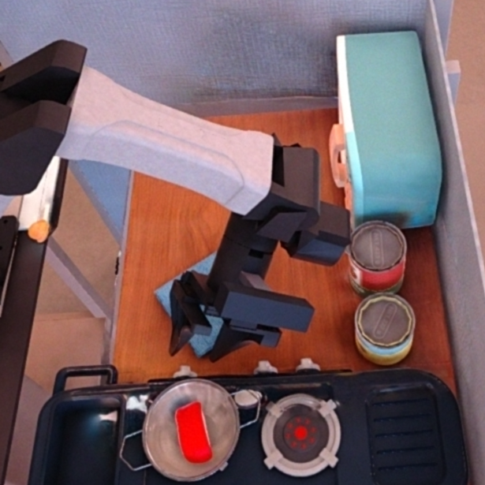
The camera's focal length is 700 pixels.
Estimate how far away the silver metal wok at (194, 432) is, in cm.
72.9
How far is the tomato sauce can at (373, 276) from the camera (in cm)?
83.2
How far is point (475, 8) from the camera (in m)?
2.07
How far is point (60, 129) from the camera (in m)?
0.53
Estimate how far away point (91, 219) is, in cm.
178.3
